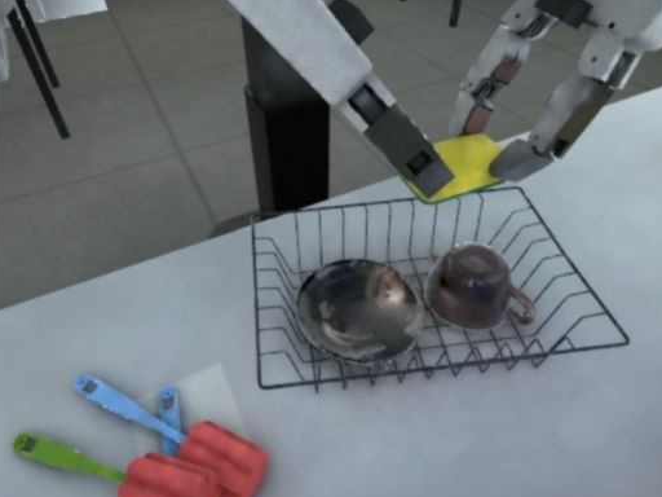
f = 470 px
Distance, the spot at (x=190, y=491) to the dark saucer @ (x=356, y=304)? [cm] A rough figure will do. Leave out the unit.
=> 29
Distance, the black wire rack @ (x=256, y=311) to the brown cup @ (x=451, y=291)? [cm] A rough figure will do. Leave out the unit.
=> 23
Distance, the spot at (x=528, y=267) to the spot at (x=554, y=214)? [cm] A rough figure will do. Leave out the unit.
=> 13
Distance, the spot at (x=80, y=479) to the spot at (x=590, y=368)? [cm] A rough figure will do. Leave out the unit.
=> 56
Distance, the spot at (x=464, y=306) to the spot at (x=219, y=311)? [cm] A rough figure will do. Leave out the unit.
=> 30
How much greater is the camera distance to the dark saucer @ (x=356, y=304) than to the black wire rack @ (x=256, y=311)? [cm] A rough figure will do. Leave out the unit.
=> 10
